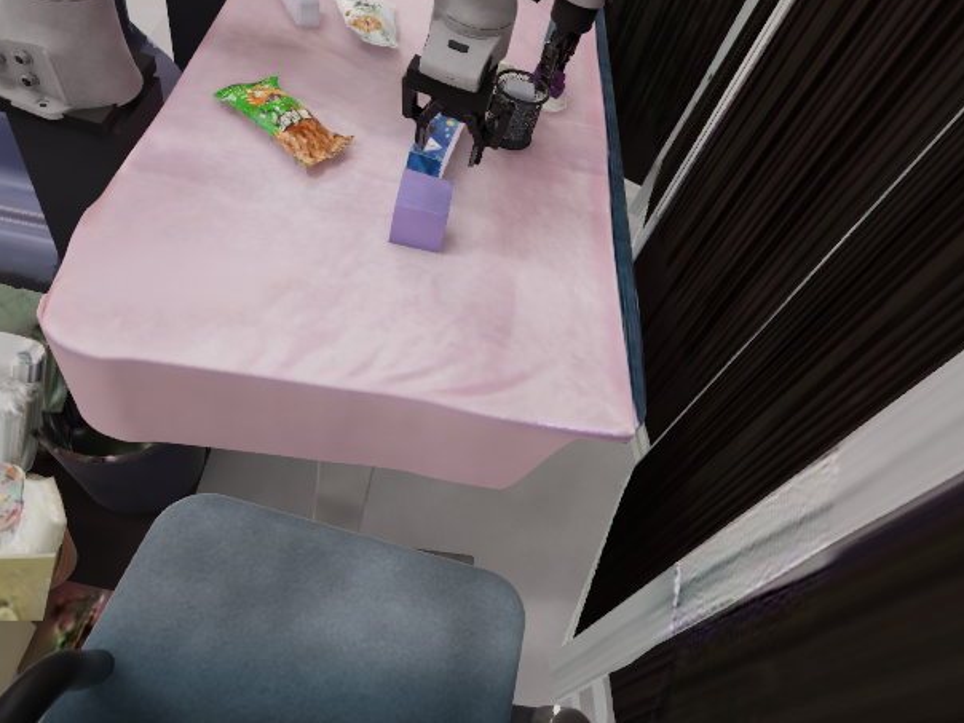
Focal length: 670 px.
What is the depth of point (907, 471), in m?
0.582
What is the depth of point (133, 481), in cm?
115.3
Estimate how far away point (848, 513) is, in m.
0.643
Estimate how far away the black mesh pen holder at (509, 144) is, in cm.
104.7
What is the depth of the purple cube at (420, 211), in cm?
88.7
